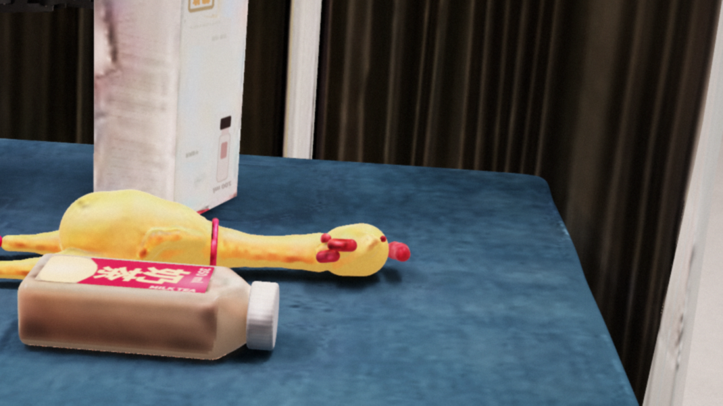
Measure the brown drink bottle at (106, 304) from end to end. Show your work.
True size ≈ 14.3 cm
Opposite edges: (17, 297), (247, 315)
Size in pixels = √((247 - 17)² + (315 - 297)²) = 231 px
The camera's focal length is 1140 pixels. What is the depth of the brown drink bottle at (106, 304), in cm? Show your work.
Distance = focal length · true size / size in pixels = 1140 · 14.3 / 231 = 70.6 cm
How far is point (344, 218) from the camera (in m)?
0.979
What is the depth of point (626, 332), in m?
1.132
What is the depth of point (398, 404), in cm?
67.4
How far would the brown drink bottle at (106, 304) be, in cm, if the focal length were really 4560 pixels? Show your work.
Distance = focal length · true size / size in pixels = 4560 · 14.3 / 231 = 282.3 cm
